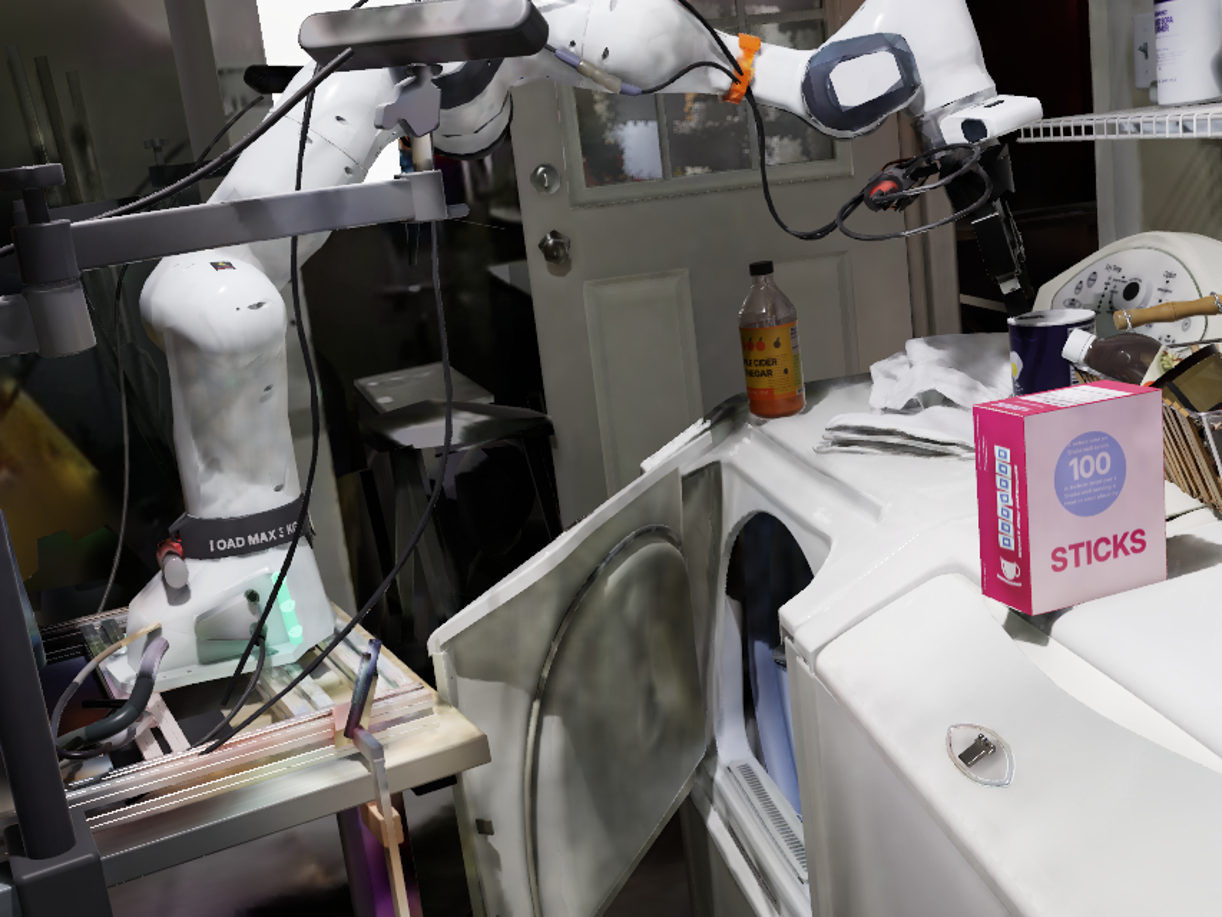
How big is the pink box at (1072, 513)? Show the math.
Physical span ≈ 15.9 cm
Endpoints: (1066, 387), (1077, 604)
Apparent span = sqrt((1077 - 1066)^2 + (604 - 387)^2) = 217 px
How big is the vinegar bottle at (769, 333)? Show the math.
Physical span ≈ 17.3 cm
Endpoints: (762, 275), (779, 418)
Apparent span = sqrt((779 - 762)^2 + (418 - 275)^2) = 144 px
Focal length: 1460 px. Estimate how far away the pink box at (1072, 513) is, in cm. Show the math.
Depth = focal length * physical span / apparent span = 1460 * 15.9 / 217 = 107.0 cm
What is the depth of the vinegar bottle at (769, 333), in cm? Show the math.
Depth = focal length * physical span / apparent span = 1460 * 17.3 / 144 = 175.4 cm
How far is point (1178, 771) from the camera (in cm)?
84.5
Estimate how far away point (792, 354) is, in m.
1.759
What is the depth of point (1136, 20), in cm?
218.9
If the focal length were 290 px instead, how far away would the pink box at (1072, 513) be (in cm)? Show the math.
Depth = focal length * physical span / apparent span = 290 * 15.9 / 217 = 21.2 cm
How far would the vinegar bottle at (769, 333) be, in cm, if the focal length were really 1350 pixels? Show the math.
Depth = focal length * physical span / apparent span = 1350 * 17.3 / 144 = 162.2 cm
